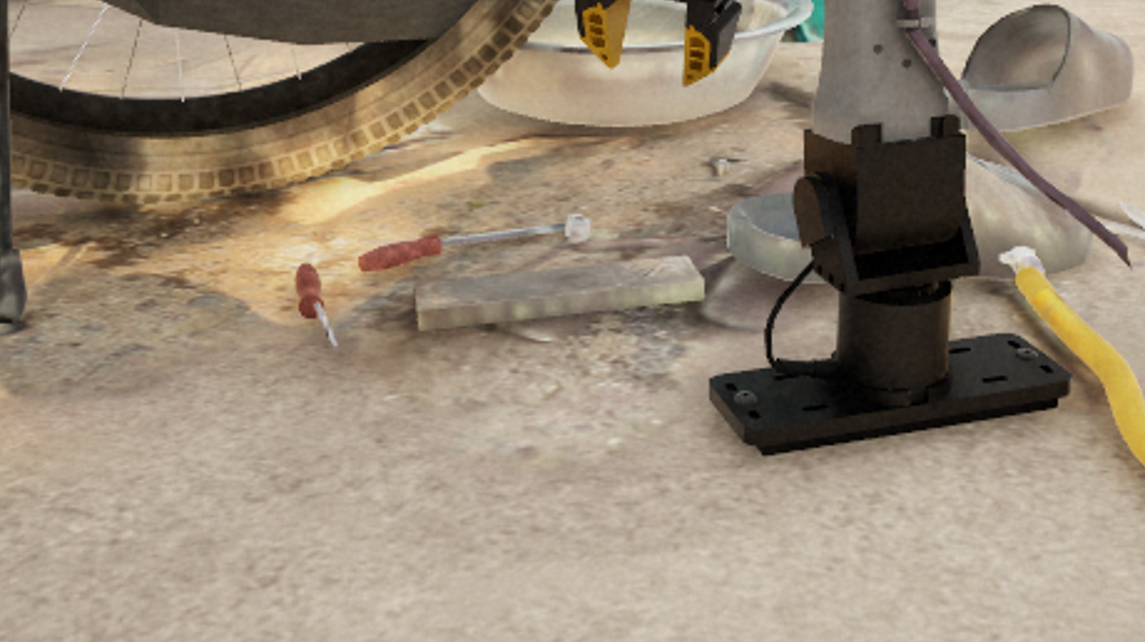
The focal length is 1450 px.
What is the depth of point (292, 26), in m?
1.157
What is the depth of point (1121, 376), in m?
0.819
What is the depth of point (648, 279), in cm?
97.3
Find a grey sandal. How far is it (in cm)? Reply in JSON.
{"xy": [1034, 70], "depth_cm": 141.2}
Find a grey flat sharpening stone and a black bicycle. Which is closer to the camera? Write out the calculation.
Grey flat sharpening stone: at (576, 294), depth ~ 95.2 cm
Black bicycle: at (73, 130), depth ~ 113.0 cm
Compare the depths: 95.2 < 113.0
Closer: grey flat sharpening stone
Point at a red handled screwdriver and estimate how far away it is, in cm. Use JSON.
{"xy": [377, 257], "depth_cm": 101.8}
